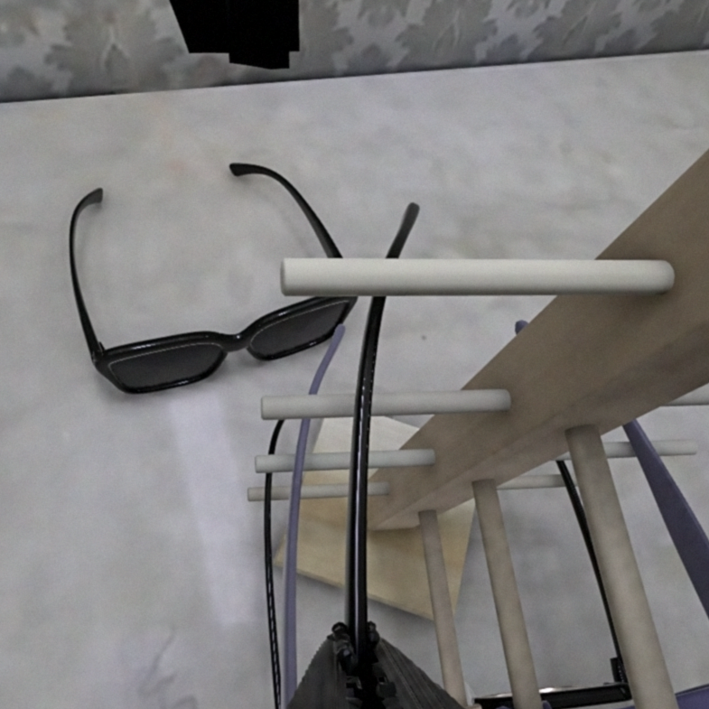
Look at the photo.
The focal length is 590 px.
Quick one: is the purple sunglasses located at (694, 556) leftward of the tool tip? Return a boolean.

False

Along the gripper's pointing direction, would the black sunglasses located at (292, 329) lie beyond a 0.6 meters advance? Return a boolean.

False

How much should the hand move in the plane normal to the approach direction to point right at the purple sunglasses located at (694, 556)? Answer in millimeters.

Right: 121 millimeters / down: 36 millimeters.

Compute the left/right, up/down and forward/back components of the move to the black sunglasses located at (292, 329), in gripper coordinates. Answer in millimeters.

Left: 16 millimeters / up: 20 millimeters / forward: 248 millimeters.

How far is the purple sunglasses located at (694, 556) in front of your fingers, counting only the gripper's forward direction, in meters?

0.102 meters.

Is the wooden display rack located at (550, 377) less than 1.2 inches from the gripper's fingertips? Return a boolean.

False

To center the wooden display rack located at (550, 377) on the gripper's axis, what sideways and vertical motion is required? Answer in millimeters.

Right: 49 millimeters / up: 36 millimeters.

